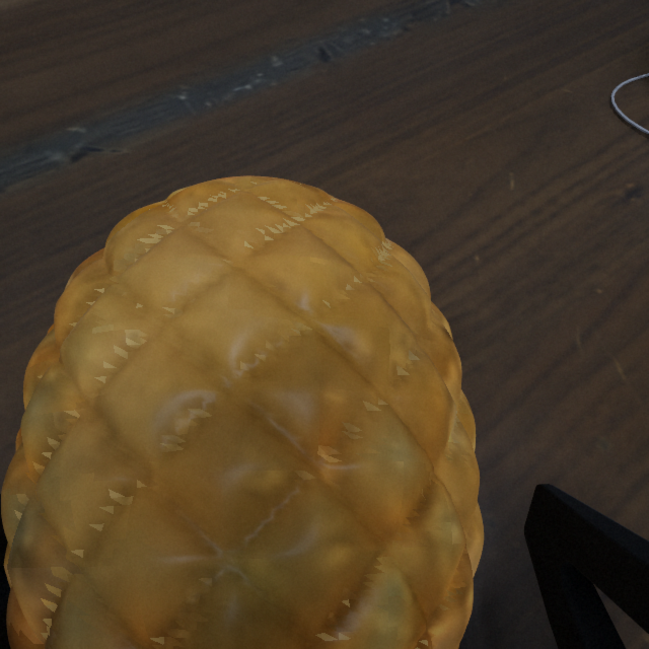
| end effector advance needed to reach the spot at (x=454, y=10) | 209 millimetres. |
| end effector advance needed to reach the spot at (x=627, y=144) | 143 millimetres. |
| end effector advance needed to reach the spot at (x=318, y=47) | 180 millimetres. |
